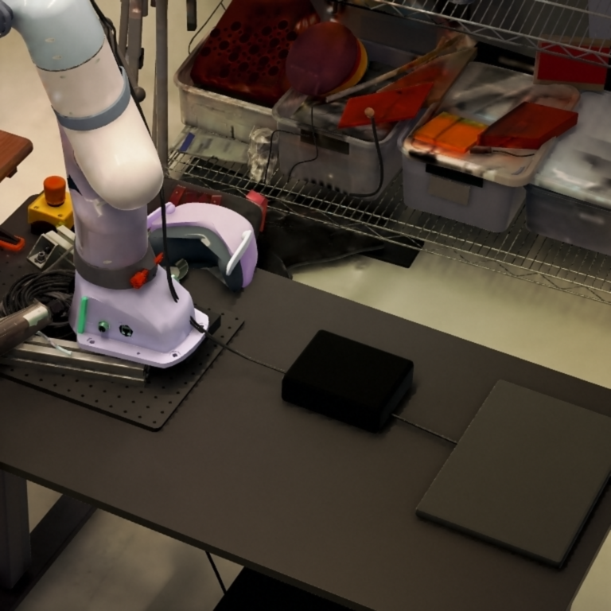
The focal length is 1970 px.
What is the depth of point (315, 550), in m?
2.86
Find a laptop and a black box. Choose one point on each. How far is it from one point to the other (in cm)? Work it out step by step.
Laptop: at (554, 460), depth ~ 299.2 cm
Black box: at (359, 389), depth ~ 305.2 cm
Difference in the image plane ~ 31.4 cm
Depth difference = 305.2 - 299.2 = 6.0 cm
Total distance = sqrt(difference in the image plane**2 + depth difference**2) = sqrt(31.4**2 + 6.0**2) = 32.0 cm
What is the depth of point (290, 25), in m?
4.61
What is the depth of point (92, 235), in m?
2.98
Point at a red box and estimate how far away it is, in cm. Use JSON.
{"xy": [544, 122], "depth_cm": 436.6}
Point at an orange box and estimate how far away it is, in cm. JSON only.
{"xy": [437, 129], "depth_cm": 435.4}
